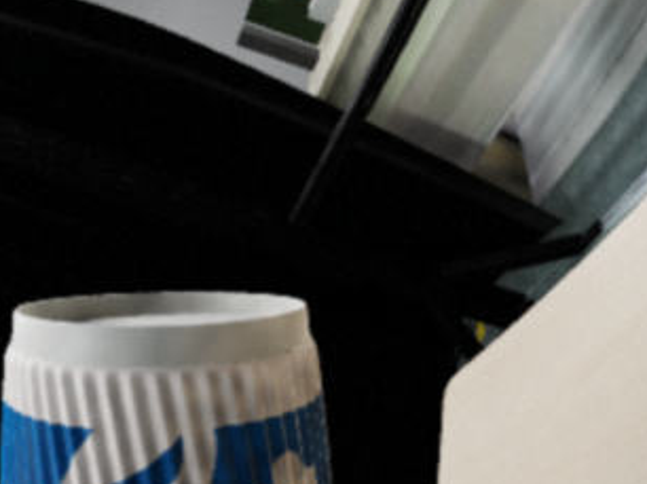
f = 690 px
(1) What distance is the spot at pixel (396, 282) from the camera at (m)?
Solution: 1.779 m
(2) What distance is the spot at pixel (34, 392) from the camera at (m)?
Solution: 0.104 m
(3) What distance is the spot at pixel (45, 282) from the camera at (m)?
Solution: 1.725 m
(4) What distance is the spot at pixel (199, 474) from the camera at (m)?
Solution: 0.101 m
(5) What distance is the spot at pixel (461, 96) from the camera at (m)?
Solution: 1.794 m
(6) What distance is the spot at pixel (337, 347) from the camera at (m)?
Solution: 1.992 m
